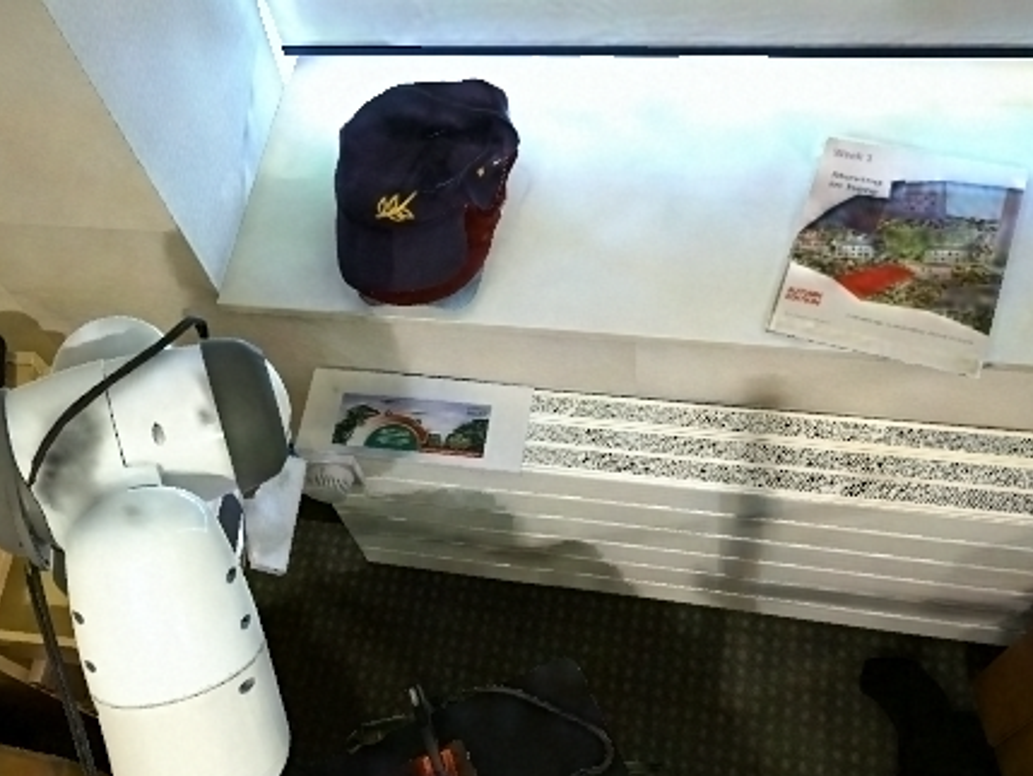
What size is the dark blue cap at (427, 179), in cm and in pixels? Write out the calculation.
Physical span ≈ 23.8 cm
Opposite edges: (427, 81), (427, 288)
Span in pixels = 288 - 81 = 207 px
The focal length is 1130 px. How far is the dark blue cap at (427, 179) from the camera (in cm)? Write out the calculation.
Depth = focal length * physical span / span in pixels = 1130 * 23.8 / 207 = 129.9 cm
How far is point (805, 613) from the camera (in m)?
1.68
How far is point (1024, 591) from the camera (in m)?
1.44
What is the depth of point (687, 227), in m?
1.34
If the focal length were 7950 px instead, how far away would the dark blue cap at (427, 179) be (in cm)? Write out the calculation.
Depth = focal length * physical span / span in pixels = 7950 * 23.8 / 207 = 914.1 cm
